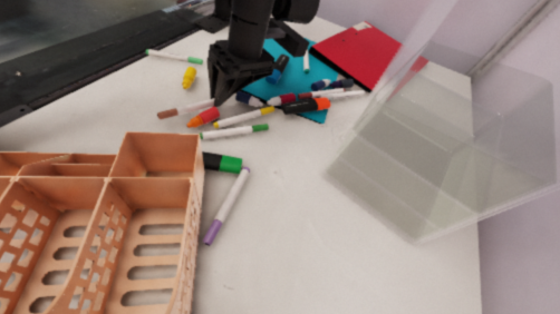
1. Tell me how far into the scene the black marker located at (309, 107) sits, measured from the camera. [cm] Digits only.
45.1
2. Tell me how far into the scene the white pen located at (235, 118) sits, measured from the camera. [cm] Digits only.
40.4
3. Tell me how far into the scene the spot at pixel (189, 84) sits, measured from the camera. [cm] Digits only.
42.9
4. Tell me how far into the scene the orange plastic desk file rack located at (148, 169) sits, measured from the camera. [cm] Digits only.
31.7
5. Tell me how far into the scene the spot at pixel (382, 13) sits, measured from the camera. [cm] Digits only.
74.5
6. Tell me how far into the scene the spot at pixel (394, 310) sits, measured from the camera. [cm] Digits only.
29.2
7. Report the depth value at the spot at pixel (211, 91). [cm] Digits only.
39.3
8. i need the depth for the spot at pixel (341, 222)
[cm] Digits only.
34.4
